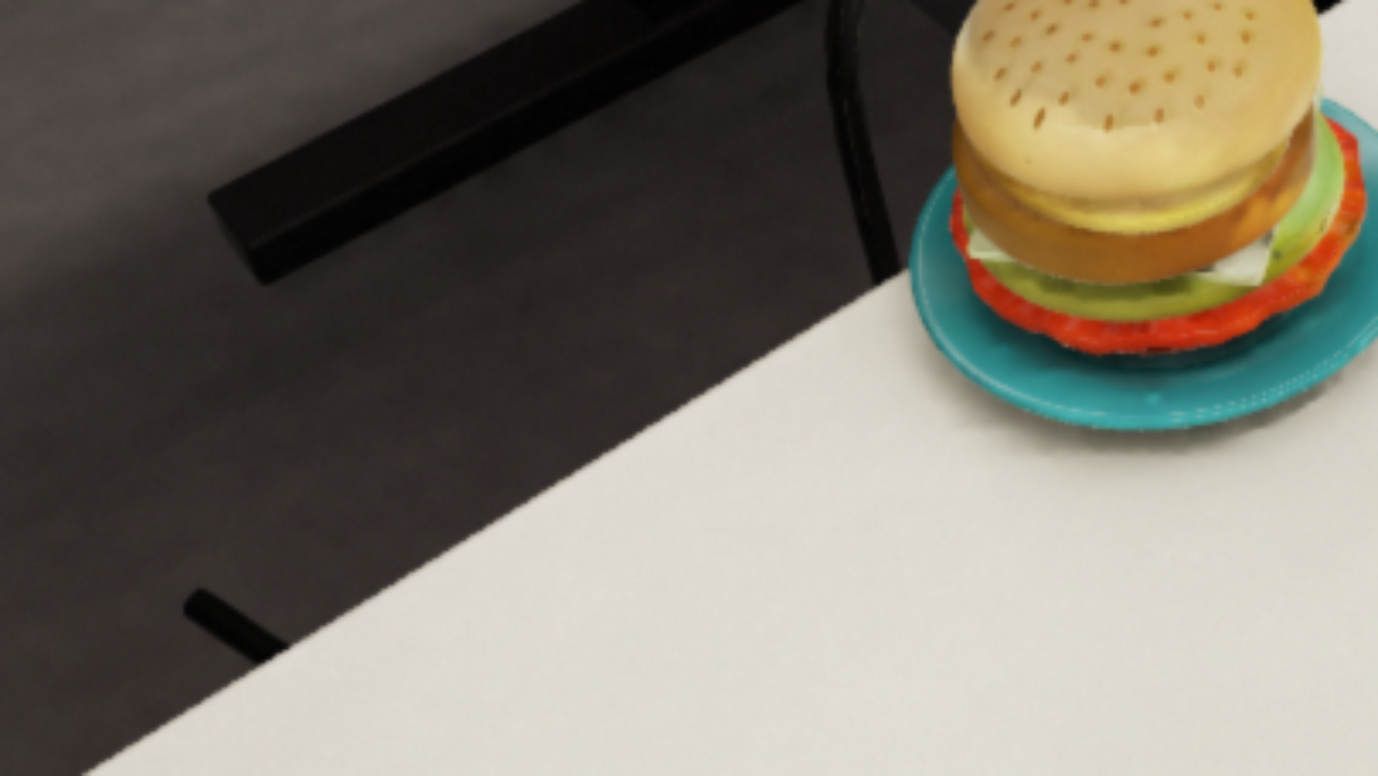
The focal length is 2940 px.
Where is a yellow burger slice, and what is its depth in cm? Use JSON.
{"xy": [1134, 219], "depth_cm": 51.8}
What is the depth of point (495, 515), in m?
1.606
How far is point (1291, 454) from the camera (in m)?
0.531
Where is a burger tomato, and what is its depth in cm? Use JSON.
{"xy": [1332, 246], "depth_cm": 54.4}
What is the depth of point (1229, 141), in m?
0.516
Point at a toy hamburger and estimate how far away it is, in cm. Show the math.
Position in the image: (1199, 8)
Opposite edges: (953, 61), (1322, 61)
Apparent size = 1322 - 953 = 369 px
Physical size: about 6.7 cm
Distance = focal length * physical size / apparent size = 2940 * 6.7 / 369 = 53.4 cm
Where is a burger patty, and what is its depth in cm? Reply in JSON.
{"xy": [1025, 243], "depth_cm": 53.0}
